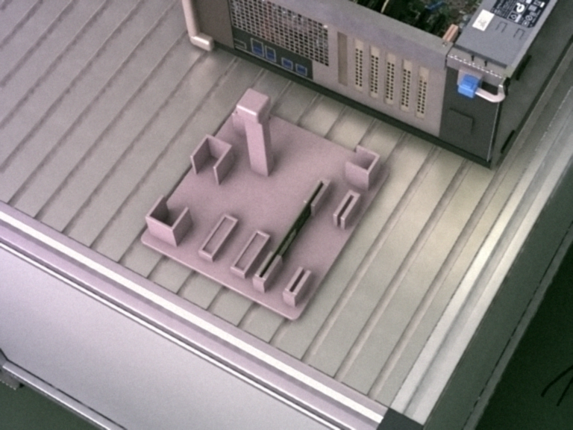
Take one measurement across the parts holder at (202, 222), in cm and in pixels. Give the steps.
Physical span ≈ 20.7 cm
Edge pixels: (191, 154), (342, 250)
Span in pixels = sqrt((342 - 191)^2 + (250 - 154)^2) = 179 px
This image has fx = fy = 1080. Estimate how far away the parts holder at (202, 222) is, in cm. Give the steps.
Distance = focal length * physical span / span in pixels = 1080 * 20.7 / 179 = 124.9 cm
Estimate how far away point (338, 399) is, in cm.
113.8
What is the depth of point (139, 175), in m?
1.281
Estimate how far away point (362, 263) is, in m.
1.215
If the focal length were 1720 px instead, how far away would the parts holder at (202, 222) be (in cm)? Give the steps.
Distance = focal length * physical span / span in pixels = 1720 * 20.7 / 179 = 198.9 cm
